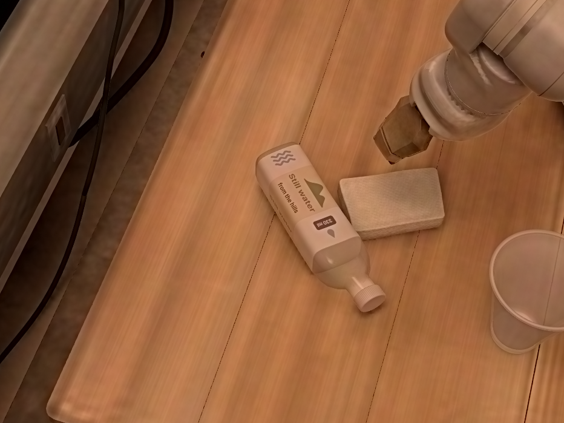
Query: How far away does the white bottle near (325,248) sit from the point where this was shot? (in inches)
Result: Roughly 42.1 inches
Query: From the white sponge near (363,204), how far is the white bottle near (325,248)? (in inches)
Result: Roughly 3.8 inches
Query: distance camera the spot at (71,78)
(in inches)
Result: Roughly 51.4 inches
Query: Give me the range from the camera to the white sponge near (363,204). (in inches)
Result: Roughly 44.9 inches
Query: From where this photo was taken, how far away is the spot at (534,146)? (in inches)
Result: Roughly 48.5 inches
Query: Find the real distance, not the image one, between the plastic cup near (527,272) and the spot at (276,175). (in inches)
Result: Roughly 11.2 inches
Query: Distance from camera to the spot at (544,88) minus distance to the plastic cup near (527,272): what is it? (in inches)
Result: Roughly -9.4 inches
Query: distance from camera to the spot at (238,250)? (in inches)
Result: Roughly 44.1 inches
